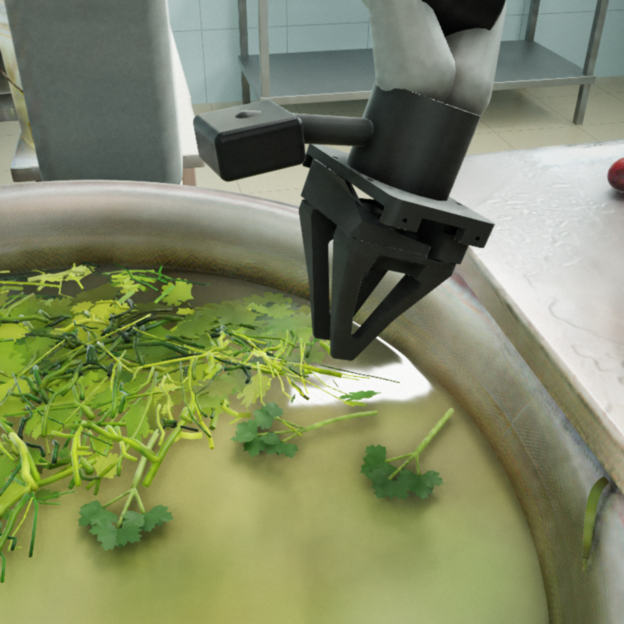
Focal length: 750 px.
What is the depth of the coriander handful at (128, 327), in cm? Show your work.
Physical size ≈ 11.0 cm
Edge pixels: (67, 326), (216, 329)
Size in pixels = √((216 - 67)² + (329 - 326)²) = 149 px
Depth = focal length · physical size / size in pixels = 750 · 11.0 / 149 = 55.4 cm
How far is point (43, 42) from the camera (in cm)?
81.5
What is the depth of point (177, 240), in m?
0.629
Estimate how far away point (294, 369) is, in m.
0.514
